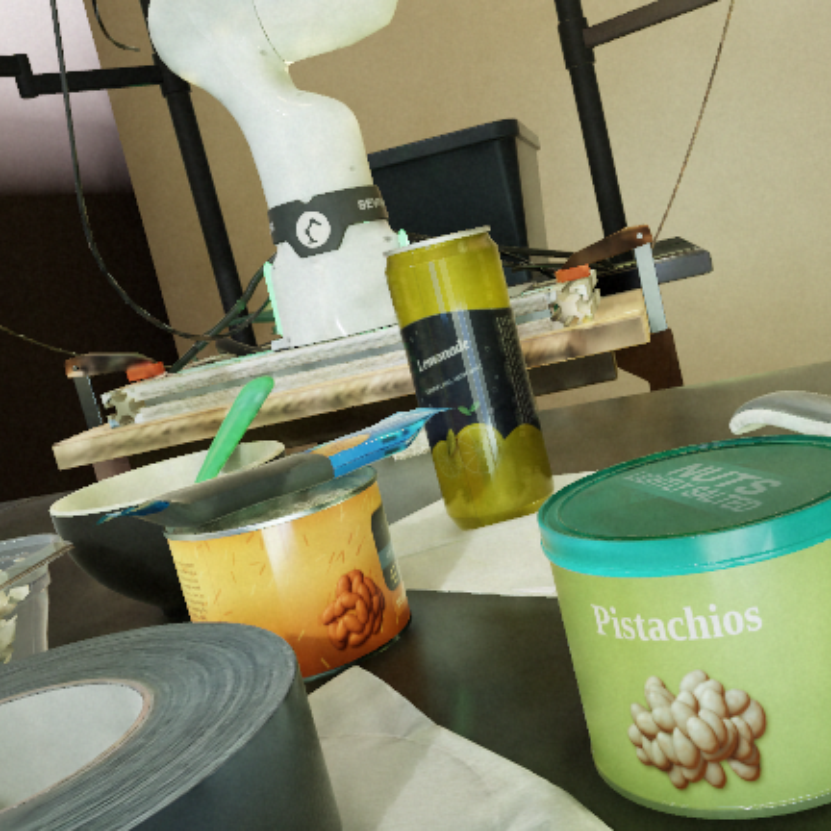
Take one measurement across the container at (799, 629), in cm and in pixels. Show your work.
Real span ≈ 5.9 cm
Edge pixels: (721, 569), (762, 817)
Span in pixels = √((762 - 721)² + (817 - 569)²) = 251 px
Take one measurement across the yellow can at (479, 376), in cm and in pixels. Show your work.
Real span ≈ 5.7 cm
Edge pixels: (415, 393), (527, 365)
Span in pixels = √((527 - 415)² + (393 - 365)²) = 115 px
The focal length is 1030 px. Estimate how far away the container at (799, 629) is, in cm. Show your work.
Distance from the camera = focal length · real span / span in pixels = 1030 · 5.9 / 251 = 24.2 cm
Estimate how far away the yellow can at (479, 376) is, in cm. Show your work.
Distance from the camera = focal length · real span / span in pixels = 1030 · 5.7 / 115 = 51.1 cm
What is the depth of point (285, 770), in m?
0.232
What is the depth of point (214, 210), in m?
1.498
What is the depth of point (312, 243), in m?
1.011
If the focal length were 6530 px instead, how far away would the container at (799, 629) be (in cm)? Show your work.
Distance from the camera = focal length · real span / span in pixels = 6530 · 5.9 / 251 = 153.5 cm
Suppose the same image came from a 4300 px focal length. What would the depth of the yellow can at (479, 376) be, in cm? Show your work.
Distance from the camera = focal length · real span / span in pixels = 4300 · 5.7 / 115 = 213.1 cm
